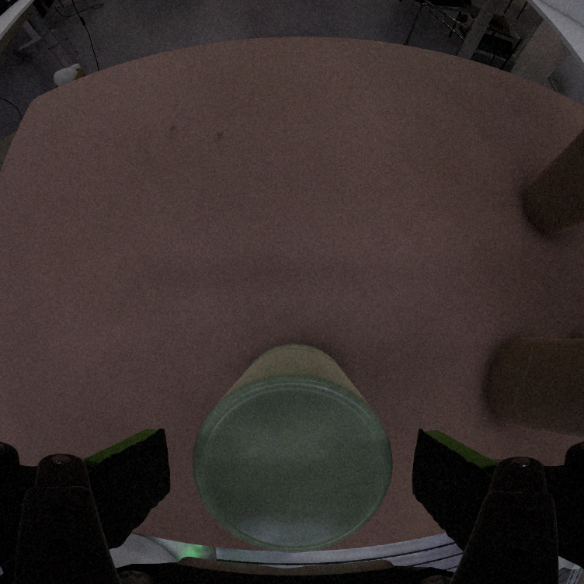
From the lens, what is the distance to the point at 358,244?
0.874 feet

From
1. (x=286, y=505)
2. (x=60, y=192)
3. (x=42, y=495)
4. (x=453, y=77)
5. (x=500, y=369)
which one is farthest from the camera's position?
(x=453, y=77)

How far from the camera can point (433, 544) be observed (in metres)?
0.326

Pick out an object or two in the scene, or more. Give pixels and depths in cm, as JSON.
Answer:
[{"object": "green cup", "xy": [318, 441], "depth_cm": 8.8}]

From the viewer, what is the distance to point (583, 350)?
14.2cm

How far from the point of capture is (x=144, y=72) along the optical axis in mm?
318

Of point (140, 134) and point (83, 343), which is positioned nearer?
point (83, 343)

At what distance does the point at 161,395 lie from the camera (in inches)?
9.64

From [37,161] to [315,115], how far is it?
1.237 ft

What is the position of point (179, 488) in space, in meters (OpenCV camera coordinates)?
(-0.103, 0.178, 0.229)

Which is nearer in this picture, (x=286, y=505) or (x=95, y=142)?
(x=286, y=505)

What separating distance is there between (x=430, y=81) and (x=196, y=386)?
1.456ft

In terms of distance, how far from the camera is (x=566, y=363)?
0.495ft

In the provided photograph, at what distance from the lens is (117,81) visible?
12.50 inches

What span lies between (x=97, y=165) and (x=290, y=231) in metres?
0.245

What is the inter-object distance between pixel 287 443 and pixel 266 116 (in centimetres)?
31.5

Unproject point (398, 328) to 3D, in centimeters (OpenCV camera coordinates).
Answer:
(9.1, 3.1, 25.3)

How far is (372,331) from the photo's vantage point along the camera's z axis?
25.3cm
